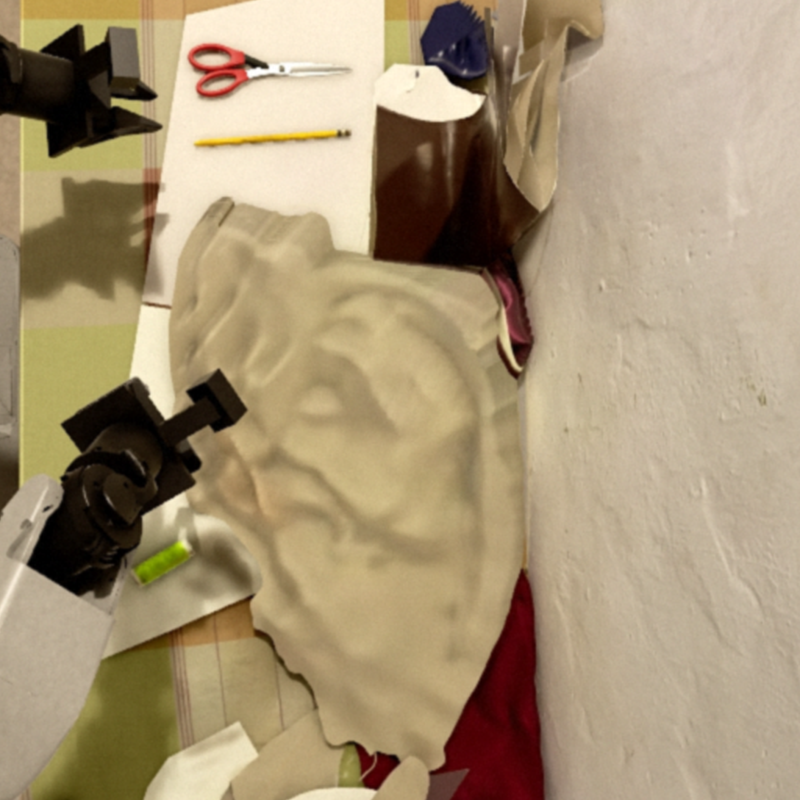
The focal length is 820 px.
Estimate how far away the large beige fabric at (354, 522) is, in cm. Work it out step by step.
Real span ≈ 57.5 cm
Edges: (332, 239), (373, 766)
Span in pixels = √((373 − 332)² + (766 − 239)²) = 529 px
Distance = focal length × real span / span in pixels = 820 × 57.5 / 529 = 89.1 cm
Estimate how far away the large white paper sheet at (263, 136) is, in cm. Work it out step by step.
Real span ≈ 23.5 cm
Edges: (168, 128), (373, 146)
Span in pixels = √((373 − 168)² + (146 − 128)²) = 206 px
Distance = focal length × real span / span in pixels = 820 × 23.5 / 206 = 93.5 cm
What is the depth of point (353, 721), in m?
0.880
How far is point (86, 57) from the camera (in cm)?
68.3
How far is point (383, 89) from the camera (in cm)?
96.1
